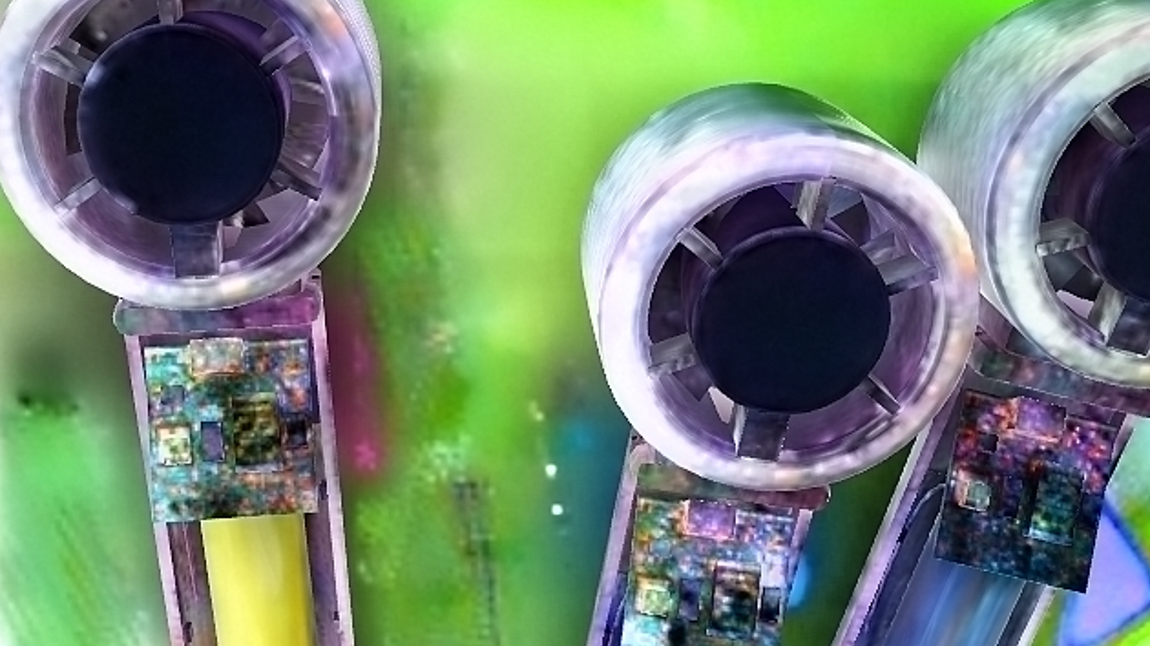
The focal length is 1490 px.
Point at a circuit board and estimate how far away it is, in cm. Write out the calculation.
Position in the image: (232, 411)
Endpoints: (225, 337), (236, 518)
Size in the image = √((236 - 225)² + (518 - 337)²) = 181 px
Physical size ≈ 3.1 cm
Depth = focal length · physical size / size in the image = 1490 · 3.1 / 181 = 25.5 cm
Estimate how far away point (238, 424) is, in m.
0.26
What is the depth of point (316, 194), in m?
0.23
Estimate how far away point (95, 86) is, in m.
0.22
